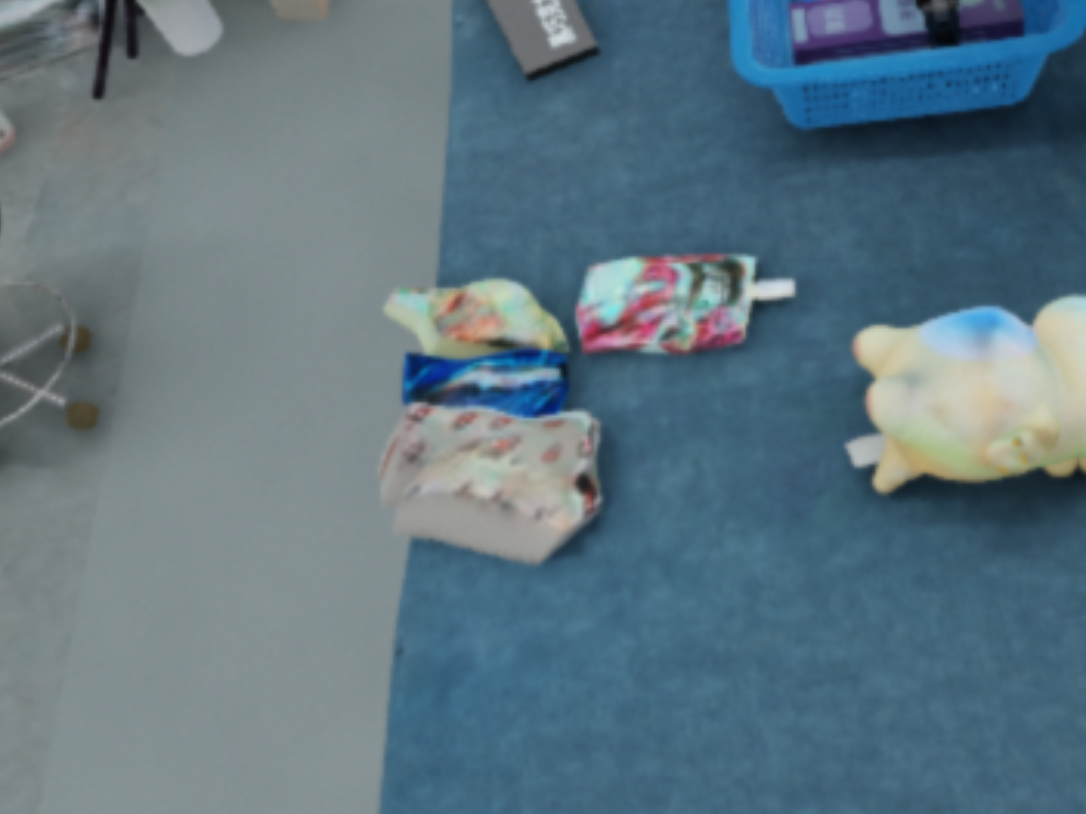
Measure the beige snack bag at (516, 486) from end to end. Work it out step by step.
Real size ≈ 16.7 cm
Opposite edges: (380, 478), (600, 491)
Size in the image = √((600 − 380)² + (491 − 478)²) = 220 px
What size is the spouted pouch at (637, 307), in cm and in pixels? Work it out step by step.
Real size ≈ 13.8 cm
Opposite edges: (575, 310), (751, 302)
Size in the image = √((751 − 575)² + (310 − 302)²) = 176 px
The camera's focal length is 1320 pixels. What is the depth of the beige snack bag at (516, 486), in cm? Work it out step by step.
Distance = focal length × real size ÷ size in the image = 1320 × 16.7 ÷ 220 = 100.2 cm
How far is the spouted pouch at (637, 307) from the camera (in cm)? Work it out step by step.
Distance = focal length × real size ÷ size in the image = 1320 × 13.8 ÷ 176 = 103.5 cm
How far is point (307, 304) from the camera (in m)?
2.05
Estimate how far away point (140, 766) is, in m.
1.68
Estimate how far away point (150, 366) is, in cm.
204.2
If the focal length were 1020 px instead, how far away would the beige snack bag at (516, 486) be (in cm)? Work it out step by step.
Distance = focal length × real size ÷ size in the image = 1020 × 16.7 ÷ 220 = 77.4 cm
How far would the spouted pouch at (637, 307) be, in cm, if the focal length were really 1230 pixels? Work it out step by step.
Distance = focal length × real size ÷ size in the image = 1230 × 13.8 ÷ 176 = 96.4 cm
